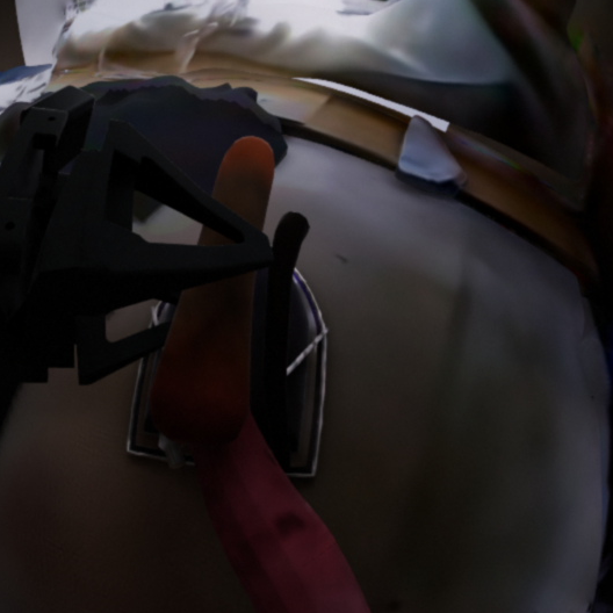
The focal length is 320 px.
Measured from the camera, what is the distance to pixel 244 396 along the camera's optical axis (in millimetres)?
109

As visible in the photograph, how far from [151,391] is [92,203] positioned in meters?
0.067

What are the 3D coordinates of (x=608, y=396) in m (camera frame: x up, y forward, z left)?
(-0.116, 0.284, -0.408)

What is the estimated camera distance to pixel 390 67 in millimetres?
451

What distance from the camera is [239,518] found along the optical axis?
0.378ft

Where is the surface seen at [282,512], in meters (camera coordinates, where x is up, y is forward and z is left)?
(-0.089, 0.119, 0.009)

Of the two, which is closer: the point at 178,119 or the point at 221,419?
the point at 221,419

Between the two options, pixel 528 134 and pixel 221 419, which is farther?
pixel 528 134

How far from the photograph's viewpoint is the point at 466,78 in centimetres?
42.5

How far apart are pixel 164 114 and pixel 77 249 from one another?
0.488 metres

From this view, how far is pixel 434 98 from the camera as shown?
46.1 centimetres

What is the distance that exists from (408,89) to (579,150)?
0.362 metres

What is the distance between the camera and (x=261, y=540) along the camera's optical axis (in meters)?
0.109

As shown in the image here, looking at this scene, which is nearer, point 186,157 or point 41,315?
point 41,315

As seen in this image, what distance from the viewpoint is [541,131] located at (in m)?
0.428

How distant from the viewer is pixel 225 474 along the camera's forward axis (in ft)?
0.418

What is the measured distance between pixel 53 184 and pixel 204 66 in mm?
612

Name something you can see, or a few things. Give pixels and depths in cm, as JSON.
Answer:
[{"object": "large plastic sack", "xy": [496, 58], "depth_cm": 37.7}, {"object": "pink iron hose", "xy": [276, 562], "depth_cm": 10.4}, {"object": "small white wedge", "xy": [413, 165], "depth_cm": 44.4}]
